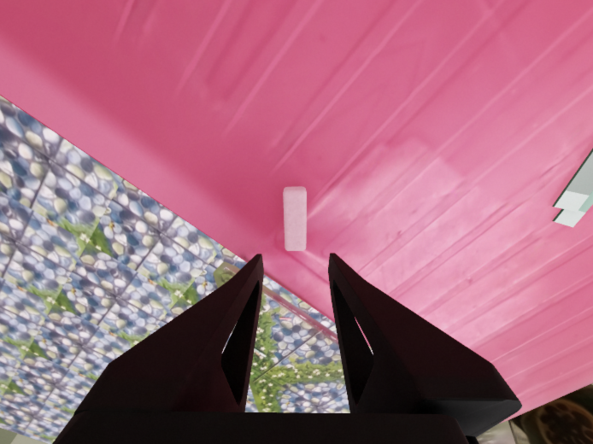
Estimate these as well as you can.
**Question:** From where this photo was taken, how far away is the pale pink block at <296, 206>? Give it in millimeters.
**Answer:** About 144 millimeters from the camera.

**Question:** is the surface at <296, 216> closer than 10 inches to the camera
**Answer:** yes

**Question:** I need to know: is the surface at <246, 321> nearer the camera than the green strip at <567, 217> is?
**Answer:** yes

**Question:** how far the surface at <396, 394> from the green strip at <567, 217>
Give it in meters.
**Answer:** About 0.230 meters, straight-line.

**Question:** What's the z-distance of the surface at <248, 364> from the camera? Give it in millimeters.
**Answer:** Roughly 85 millimeters from the viewpoint.

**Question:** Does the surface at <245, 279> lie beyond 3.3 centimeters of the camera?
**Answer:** yes

